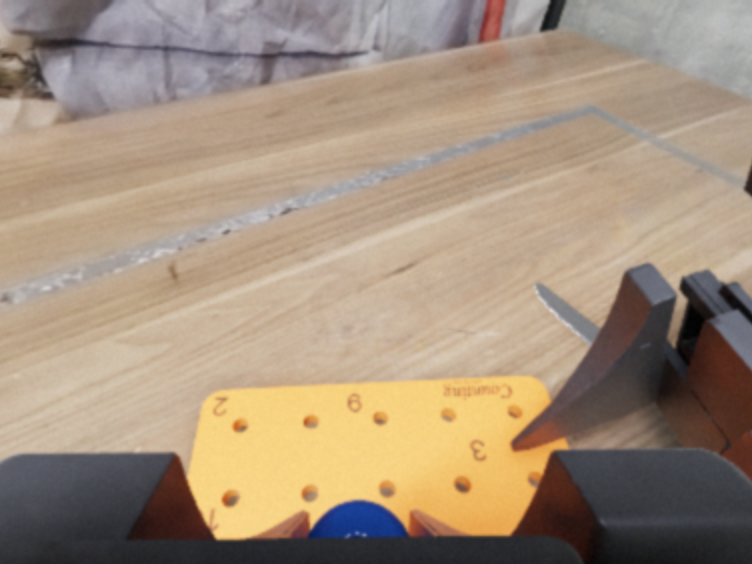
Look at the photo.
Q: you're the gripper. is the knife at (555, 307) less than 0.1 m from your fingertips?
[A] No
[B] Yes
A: [A]
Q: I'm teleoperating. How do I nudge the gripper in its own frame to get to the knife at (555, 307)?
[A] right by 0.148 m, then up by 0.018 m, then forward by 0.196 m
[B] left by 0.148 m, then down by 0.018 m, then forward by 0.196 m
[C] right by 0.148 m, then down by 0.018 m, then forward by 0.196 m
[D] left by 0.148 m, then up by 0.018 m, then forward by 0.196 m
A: [C]
